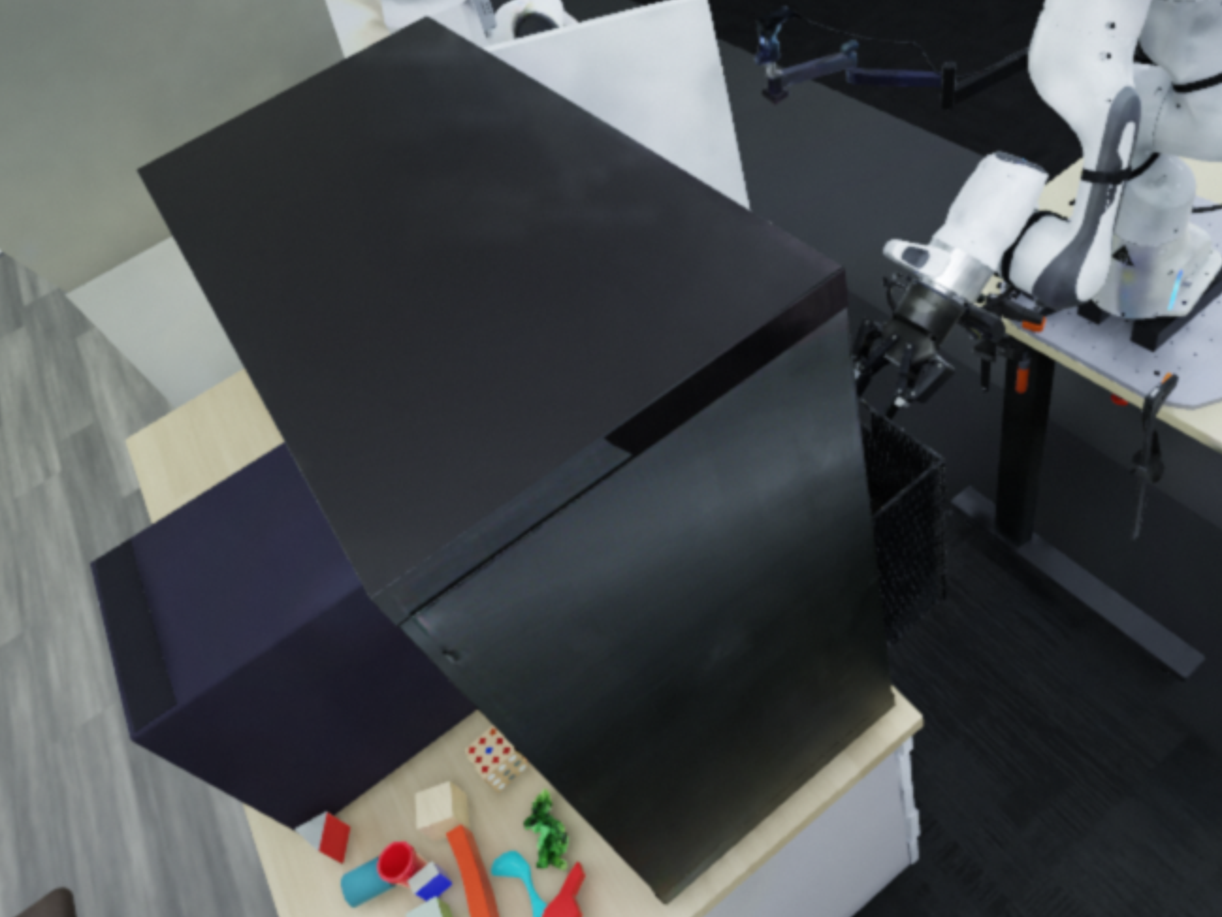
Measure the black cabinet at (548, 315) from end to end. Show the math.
Physical span ≈ 102.5 cm
Edge pixels: (394, 32), (803, 783)
Span in pixels = √((803 − 394)² + (783 − 32)²) = 855 px
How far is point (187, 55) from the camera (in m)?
1.500
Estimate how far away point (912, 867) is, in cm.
186.4
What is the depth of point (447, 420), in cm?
63.2
